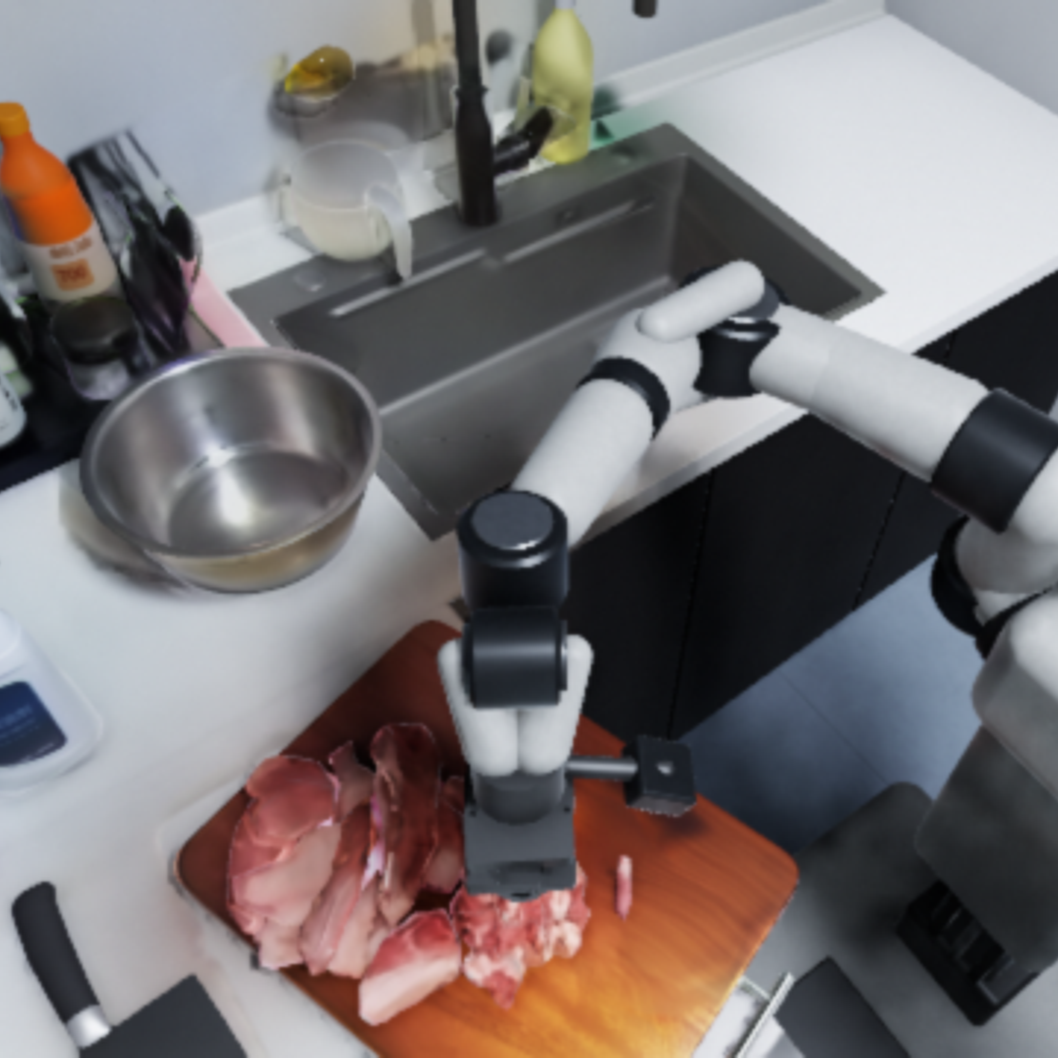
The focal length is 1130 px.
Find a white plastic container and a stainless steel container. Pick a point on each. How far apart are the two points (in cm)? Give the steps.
White plastic container: at (345, 201), depth ~ 126.0 cm
Stainless steel container: at (218, 451), depth ~ 113.4 cm
Difference across the image ~ 30.3 cm
Depth difference = 126.0 - 113.4 = 12.6 cm
Straight-line distance = sqrt(difference across the image**2 + depth difference**2) = sqrt(30.3**2 + 12.6**2) = 32.8 cm
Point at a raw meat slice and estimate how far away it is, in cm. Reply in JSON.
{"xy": [421, 947], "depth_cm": 80.8}
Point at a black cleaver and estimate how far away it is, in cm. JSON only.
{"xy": [45, 941], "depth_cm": 81.1}
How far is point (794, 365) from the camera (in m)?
0.81
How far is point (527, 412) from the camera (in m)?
1.50
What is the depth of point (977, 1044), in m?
1.41
